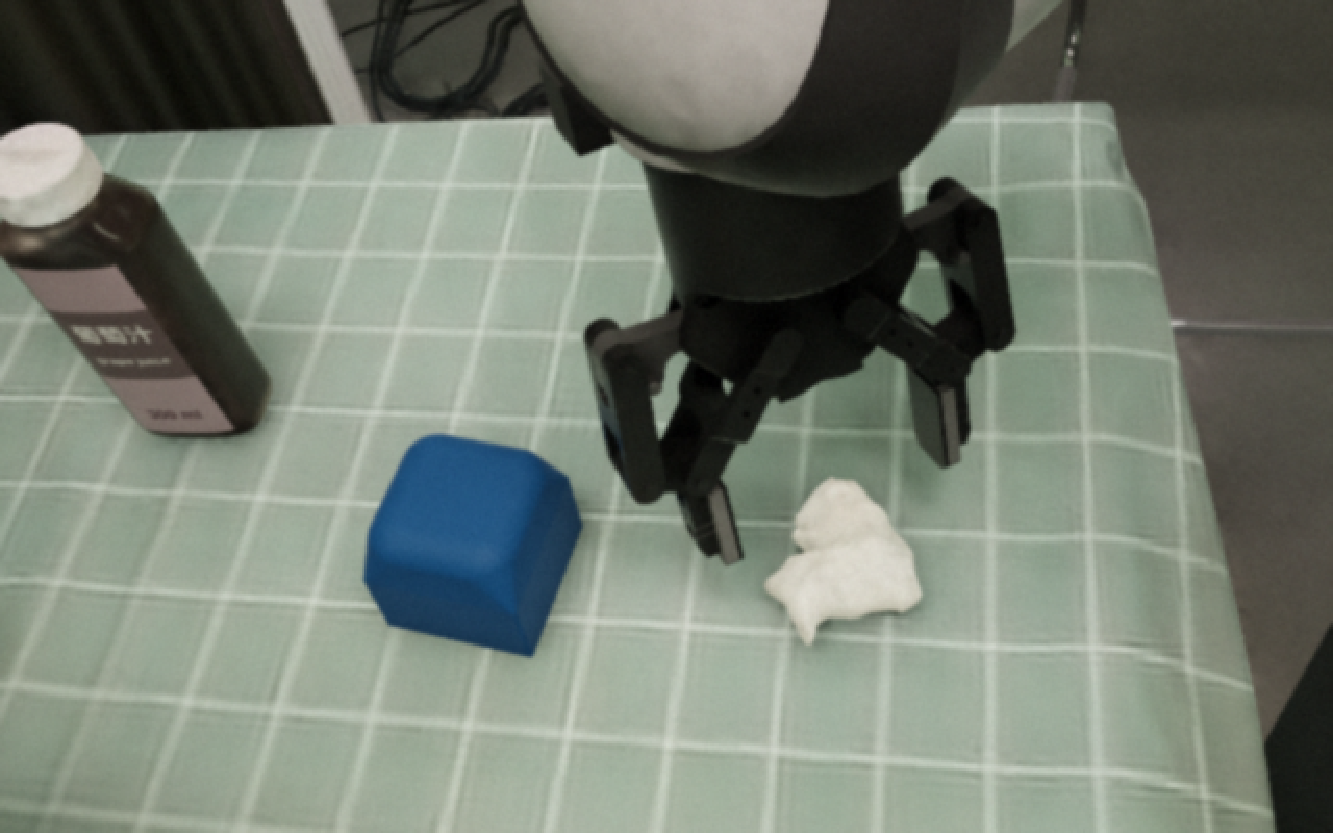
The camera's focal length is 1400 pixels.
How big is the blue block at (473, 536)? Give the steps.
Physical span: about 8.1 cm
Edge pixels: (450, 639), (494, 444)
Span in the image = sqrt((494 - 450)^2 + (639 - 444)^2) = 200 px
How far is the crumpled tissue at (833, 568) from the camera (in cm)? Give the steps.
Physical span: about 5.2 cm
Edge pixels: (783, 603), (891, 528)
Span in the image = sqrt((891 - 783)^2 + (603 - 528)^2) = 131 px
Distance = focal length * physical span / span in the image = 1400 * 5.2 / 131 = 55.6 cm
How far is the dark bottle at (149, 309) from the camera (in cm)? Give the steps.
Physical span: about 6.3 cm
Edge pixels: (81, 355), (205, 272)
Span in the image = sqrt((205 - 81)^2 + (355 - 272)^2) = 149 px
Distance = focal length * physical span / span in the image = 1400 * 6.3 / 149 = 59.2 cm
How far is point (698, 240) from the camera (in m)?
0.405
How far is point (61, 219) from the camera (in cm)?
51.9
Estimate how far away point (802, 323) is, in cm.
44.5
